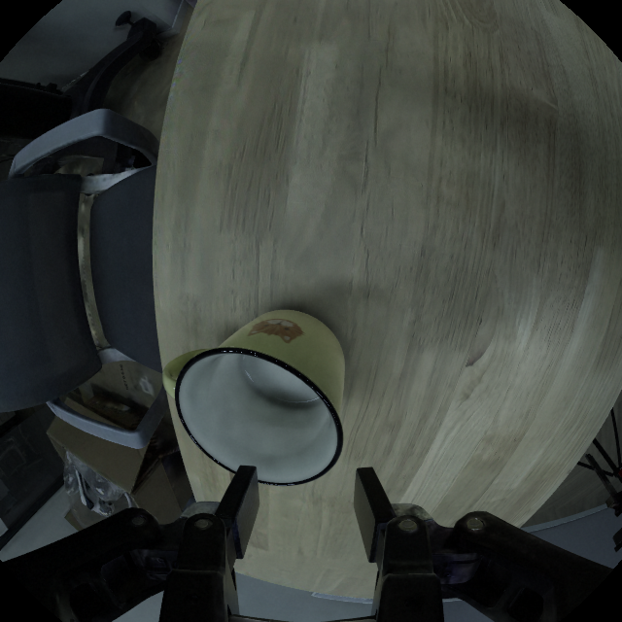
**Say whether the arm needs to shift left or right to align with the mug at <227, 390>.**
left

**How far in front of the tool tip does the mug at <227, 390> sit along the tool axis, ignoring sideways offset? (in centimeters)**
roughly 8 cm

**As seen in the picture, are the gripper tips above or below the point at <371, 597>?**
above

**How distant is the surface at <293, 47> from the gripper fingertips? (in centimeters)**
roughly 27 cm

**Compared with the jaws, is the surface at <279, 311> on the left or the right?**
left

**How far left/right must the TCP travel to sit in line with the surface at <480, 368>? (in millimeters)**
136 mm right

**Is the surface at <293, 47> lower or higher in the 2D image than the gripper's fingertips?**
higher

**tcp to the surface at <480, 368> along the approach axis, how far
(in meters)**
roughly 0.08 m

